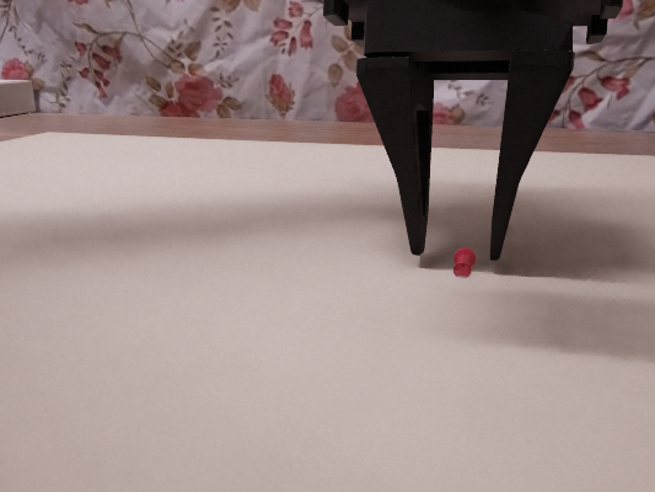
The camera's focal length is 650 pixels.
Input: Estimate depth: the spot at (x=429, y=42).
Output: ~8.8 inches.
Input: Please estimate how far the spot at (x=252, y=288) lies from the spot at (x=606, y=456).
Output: ~5.4 inches.
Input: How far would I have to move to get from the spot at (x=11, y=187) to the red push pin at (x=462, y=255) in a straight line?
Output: ~11.9 inches.
